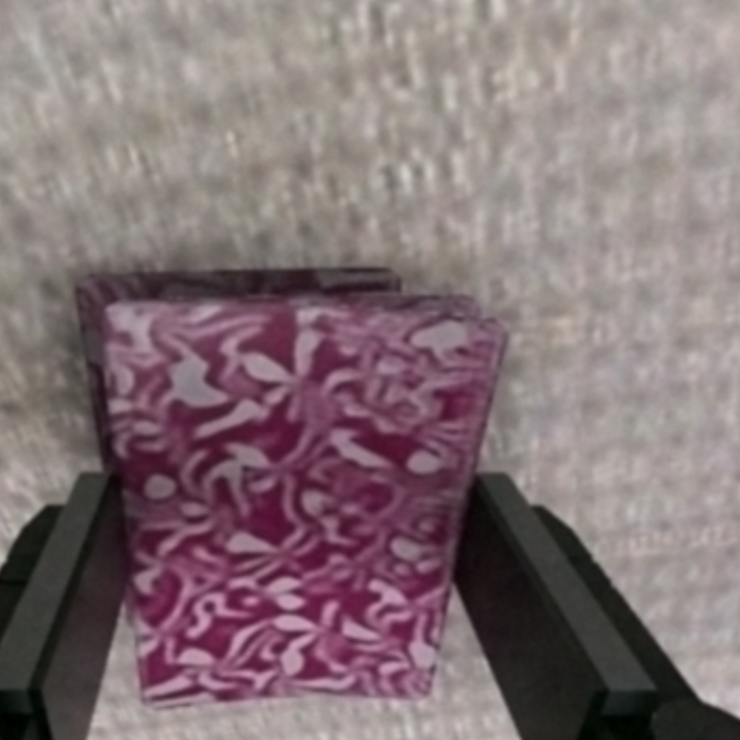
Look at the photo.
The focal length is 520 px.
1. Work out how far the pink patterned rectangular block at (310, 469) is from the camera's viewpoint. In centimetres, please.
9.0
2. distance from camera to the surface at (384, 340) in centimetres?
7.9
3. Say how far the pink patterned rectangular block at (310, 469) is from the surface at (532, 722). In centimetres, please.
4.2
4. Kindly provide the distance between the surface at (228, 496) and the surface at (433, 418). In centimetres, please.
3.7
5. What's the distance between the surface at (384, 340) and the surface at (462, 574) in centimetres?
4.5
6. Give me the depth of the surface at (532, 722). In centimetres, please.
8.0
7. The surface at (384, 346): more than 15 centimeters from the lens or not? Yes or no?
No.
